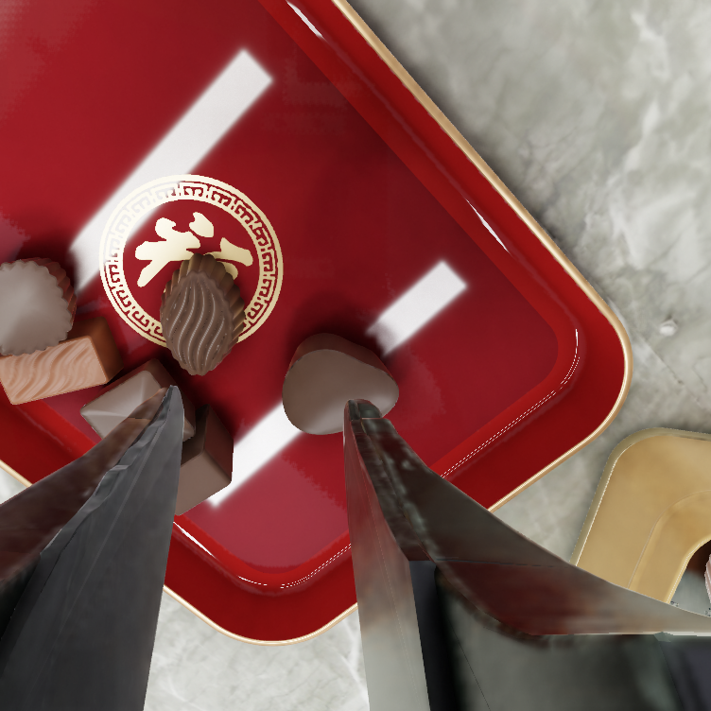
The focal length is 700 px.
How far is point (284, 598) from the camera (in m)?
0.26
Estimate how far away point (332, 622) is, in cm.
24.2
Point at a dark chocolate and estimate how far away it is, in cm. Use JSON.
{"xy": [199, 338], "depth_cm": 20.7}
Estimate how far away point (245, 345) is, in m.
0.22
